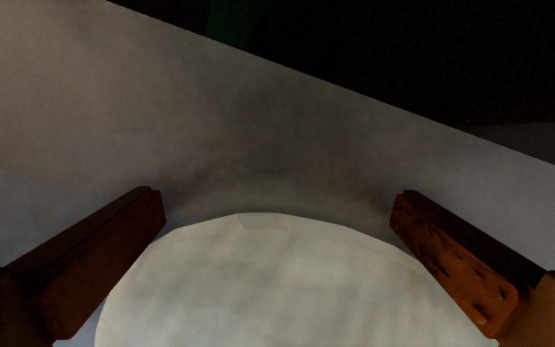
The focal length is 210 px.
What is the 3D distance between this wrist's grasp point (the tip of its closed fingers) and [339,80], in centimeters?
61.6

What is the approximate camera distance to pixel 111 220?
4.8 cm

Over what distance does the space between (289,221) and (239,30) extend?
2.160ft

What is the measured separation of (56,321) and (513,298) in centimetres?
7.4

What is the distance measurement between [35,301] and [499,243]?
0.083 metres

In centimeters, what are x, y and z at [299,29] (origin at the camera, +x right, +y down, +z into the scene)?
(3.5, -22.8, 32.9)

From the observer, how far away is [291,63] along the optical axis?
1.549 ft

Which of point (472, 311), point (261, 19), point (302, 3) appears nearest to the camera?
point (472, 311)

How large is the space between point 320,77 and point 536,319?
0.622 m

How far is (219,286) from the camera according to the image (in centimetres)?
4.5

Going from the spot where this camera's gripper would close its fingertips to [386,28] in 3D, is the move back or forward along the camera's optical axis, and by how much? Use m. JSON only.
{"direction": "forward", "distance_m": 0.505}

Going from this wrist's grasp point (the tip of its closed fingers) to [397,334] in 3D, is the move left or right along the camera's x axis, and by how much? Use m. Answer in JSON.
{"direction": "right", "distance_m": 0.025}

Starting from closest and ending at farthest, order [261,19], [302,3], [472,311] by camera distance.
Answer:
[472,311]
[302,3]
[261,19]

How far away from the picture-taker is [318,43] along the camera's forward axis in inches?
14.93

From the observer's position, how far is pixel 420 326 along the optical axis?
46mm

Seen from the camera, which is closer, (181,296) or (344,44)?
(181,296)

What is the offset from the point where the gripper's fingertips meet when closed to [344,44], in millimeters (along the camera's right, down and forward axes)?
(185, -369, 509)

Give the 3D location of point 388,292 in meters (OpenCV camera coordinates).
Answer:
(0.025, 0.027, 0.047)

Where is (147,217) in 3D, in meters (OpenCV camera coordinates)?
(-0.036, 0.012, 0.057)

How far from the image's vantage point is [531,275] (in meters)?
0.035

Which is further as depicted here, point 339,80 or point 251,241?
point 339,80

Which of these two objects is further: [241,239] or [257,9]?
[257,9]

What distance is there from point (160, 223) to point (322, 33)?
1.291 feet

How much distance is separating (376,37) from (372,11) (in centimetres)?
6.5

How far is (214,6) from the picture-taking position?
556mm

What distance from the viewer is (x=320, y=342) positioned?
1.65 inches

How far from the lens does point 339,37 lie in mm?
572
